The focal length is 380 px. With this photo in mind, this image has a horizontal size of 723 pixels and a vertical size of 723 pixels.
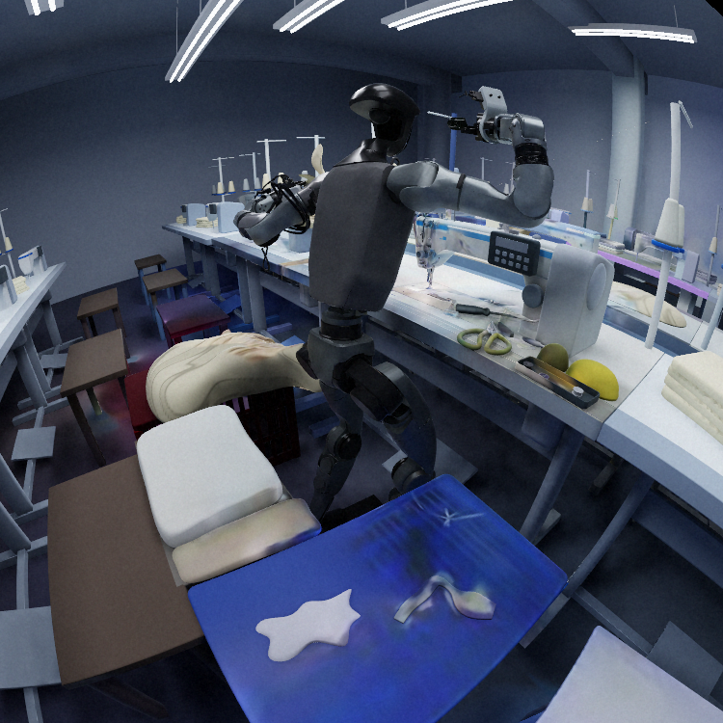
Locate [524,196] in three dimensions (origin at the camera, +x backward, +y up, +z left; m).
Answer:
(-0.525, 0.267, -0.259)

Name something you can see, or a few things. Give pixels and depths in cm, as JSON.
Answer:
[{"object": "tray", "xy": [564, 384], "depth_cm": 62.4}, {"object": "white seat cushion", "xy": [178, 469], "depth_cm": 78.4}, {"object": "white scrap", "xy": [314, 619], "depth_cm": 51.7}, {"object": "blue plastic basket", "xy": [418, 660], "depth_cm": 45.4}, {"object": "beige rounded block", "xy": [267, 540], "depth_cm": 66.0}]

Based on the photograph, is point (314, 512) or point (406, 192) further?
point (314, 512)

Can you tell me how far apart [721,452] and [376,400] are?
686 millimetres

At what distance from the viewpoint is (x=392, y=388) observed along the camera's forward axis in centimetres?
73.7

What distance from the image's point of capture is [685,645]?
0.584 metres

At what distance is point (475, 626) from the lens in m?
0.505

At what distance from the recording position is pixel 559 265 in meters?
0.679

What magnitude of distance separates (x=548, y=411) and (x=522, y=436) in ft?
1.518

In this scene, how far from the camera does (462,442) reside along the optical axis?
1.625 m

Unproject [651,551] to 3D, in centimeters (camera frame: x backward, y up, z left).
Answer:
(-101.6, -68.1, -113.8)

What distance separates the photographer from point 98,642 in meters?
0.416

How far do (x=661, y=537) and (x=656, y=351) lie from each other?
19.06 inches

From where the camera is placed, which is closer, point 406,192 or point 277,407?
point 406,192

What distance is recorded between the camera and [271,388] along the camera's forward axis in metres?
1.239

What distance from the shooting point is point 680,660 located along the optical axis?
1.826 ft

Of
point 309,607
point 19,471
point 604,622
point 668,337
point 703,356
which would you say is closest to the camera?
point 309,607

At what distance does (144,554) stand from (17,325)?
1.189 metres
